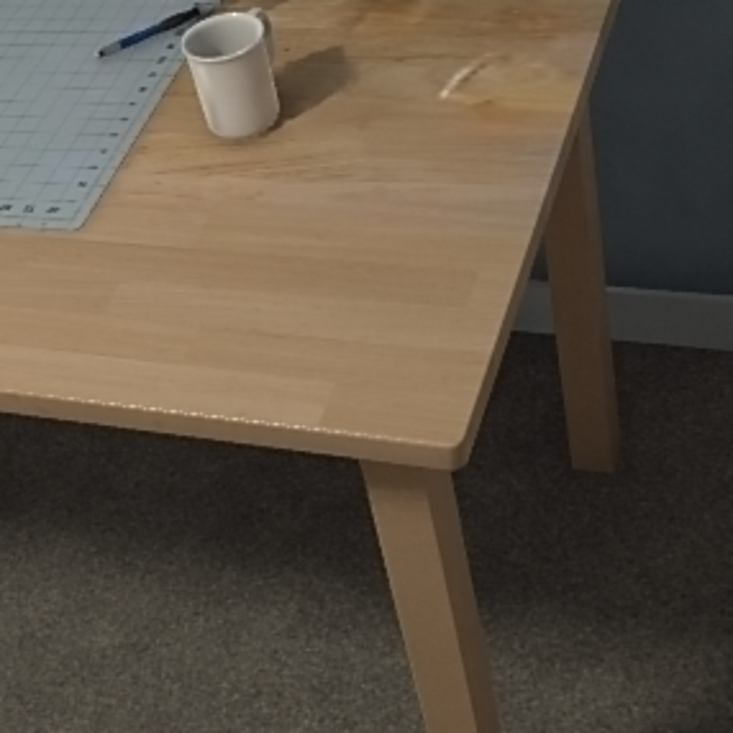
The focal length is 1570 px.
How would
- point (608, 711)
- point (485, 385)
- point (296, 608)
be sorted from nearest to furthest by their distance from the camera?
point (485, 385) → point (608, 711) → point (296, 608)

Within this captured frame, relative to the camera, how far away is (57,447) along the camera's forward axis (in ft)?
7.433

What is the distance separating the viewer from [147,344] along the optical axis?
4.155 ft

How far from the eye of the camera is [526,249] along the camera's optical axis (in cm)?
127.4

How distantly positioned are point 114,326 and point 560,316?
2.449 ft

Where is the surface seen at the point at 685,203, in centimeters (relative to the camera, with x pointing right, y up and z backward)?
(40.8, 21.0, -204.6)

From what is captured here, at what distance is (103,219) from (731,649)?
2.999 feet

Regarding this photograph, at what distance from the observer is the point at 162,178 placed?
142.8 centimetres

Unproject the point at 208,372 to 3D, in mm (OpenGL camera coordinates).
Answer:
(-124, -5, -1231)

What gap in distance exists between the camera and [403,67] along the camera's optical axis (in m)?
1.491

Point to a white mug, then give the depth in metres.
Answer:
(237, 62), 1.387 metres

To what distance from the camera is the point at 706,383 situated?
7.070 ft

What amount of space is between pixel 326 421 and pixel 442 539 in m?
0.202

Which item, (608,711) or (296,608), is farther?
(296,608)

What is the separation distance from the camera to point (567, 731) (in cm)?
181.4

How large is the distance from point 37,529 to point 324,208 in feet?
3.192

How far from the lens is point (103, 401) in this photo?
1.227 metres
